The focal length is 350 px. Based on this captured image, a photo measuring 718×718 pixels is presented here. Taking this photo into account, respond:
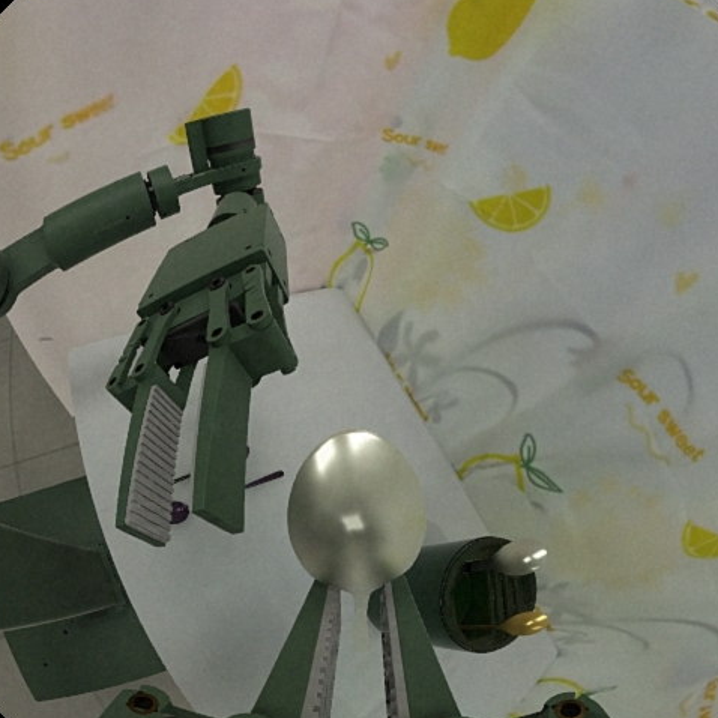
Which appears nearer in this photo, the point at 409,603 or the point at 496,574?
the point at 409,603

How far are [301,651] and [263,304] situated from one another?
0.13m

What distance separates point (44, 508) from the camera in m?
0.59

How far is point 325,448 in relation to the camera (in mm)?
85

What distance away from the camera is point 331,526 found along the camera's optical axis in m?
0.08

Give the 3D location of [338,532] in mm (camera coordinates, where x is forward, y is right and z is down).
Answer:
(80, -5, 43)

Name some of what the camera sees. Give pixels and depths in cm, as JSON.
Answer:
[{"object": "gold spoon", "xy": [524, 621], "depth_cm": 26.0}, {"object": "silver spoon", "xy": [380, 499], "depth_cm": 8.2}]

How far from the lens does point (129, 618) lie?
54.3 cm

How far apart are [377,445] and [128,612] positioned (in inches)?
36.78

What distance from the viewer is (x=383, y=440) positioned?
87 mm

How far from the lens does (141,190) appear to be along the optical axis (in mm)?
257

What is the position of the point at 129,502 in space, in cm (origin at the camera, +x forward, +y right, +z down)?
(9.8, -8.2, 5.0)

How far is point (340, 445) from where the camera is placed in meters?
0.09

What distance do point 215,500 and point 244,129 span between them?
1.119 feet

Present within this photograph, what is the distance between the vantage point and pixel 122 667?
0.46 metres

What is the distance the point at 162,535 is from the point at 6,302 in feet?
1.02

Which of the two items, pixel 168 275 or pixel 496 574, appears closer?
pixel 168 275

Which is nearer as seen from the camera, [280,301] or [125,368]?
[125,368]
